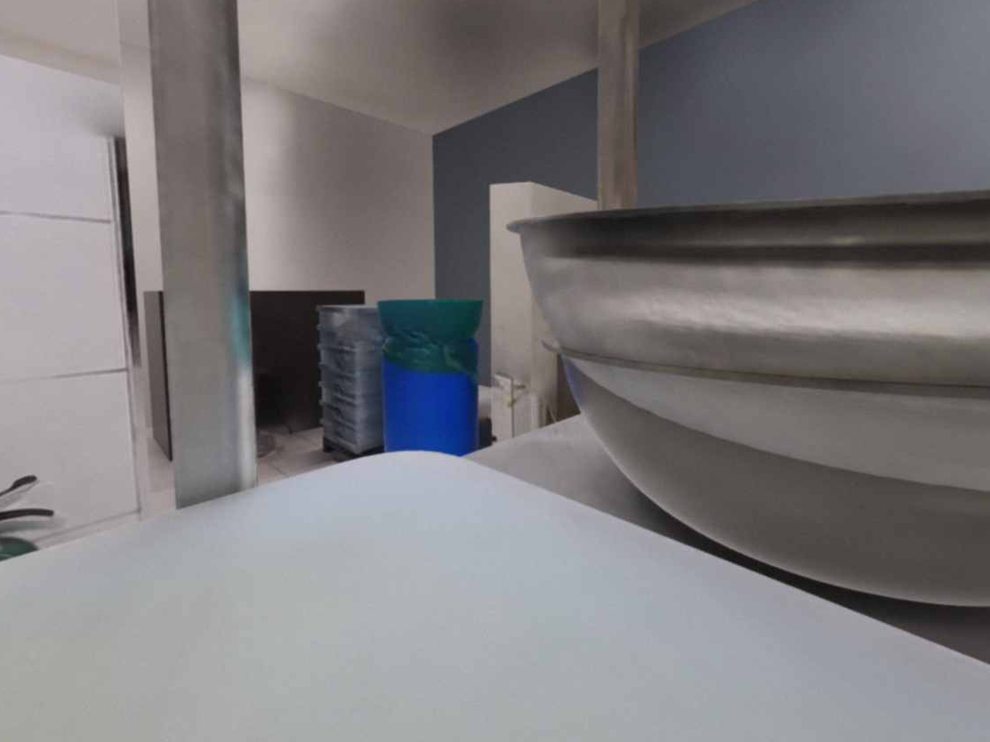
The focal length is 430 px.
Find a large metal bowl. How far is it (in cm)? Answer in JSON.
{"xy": [764, 290], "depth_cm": 8.8}
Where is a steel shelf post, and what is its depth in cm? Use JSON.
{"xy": [205, 283], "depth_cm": 12.3}
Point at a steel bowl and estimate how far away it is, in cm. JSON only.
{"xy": [936, 538], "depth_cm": 9.3}
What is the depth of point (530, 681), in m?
0.065
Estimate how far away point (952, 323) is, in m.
0.074
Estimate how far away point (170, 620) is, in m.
0.077
